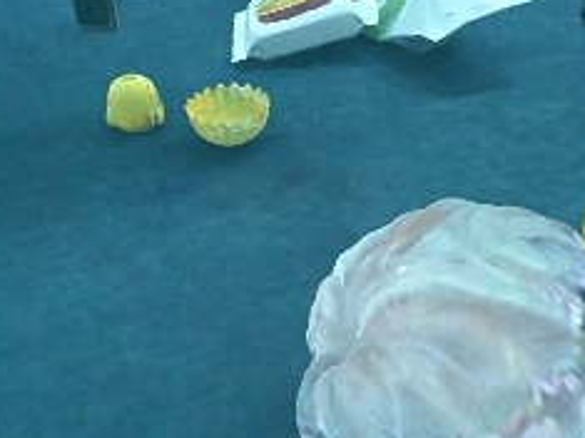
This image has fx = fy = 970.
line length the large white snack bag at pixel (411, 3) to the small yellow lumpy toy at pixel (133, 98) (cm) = 18.5
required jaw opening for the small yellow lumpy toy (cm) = 3.1
